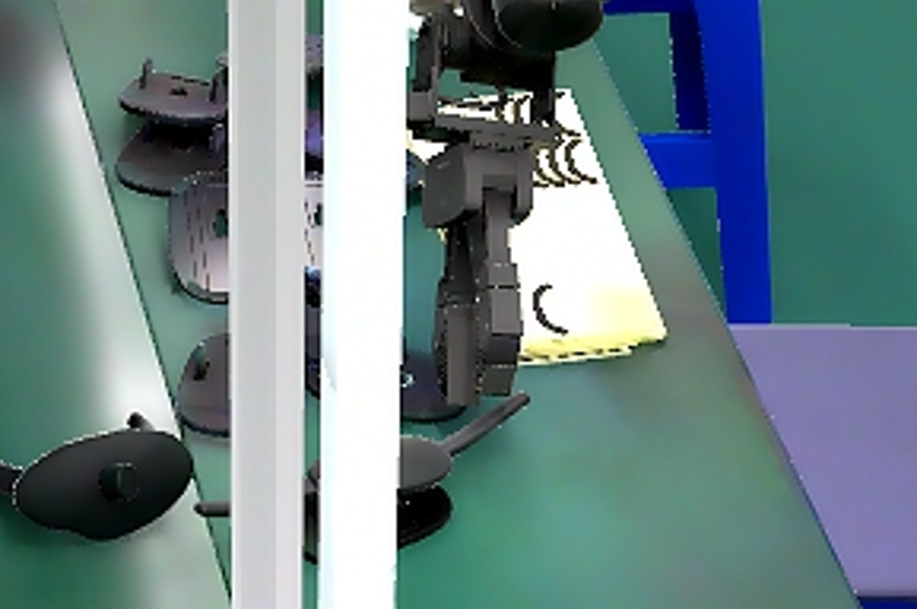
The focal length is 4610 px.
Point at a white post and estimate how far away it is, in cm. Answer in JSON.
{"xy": [344, 404], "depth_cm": 278.8}
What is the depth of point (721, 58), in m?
4.636
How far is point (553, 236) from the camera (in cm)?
360.3
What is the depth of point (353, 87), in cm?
265.1
